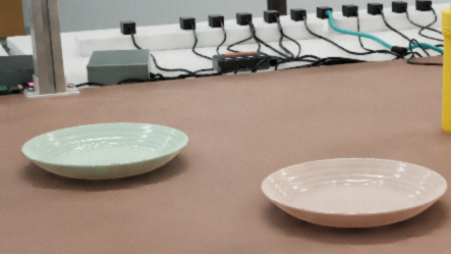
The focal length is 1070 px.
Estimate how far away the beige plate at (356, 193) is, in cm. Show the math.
True size ≈ 19.1 cm
Edges: (262, 192), (444, 192)
Size in pixels = 444 − 262 = 182 px
Distance = focal length × true size ÷ size in pixels = 1070 × 19.1 ÷ 182 = 112.3 cm
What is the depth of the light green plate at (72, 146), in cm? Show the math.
True size ≈ 18.8 cm
Edges: (24, 155), (184, 147)
Size in pixels = √((184 − 24)² + (155 − 147)²) = 160 px
Distance = focal length × true size ÷ size in pixels = 1070 × 18.8 ÷ 160 = 125.7 cm
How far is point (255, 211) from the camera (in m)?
1.142
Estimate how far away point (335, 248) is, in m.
1.036
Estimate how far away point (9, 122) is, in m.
1.517
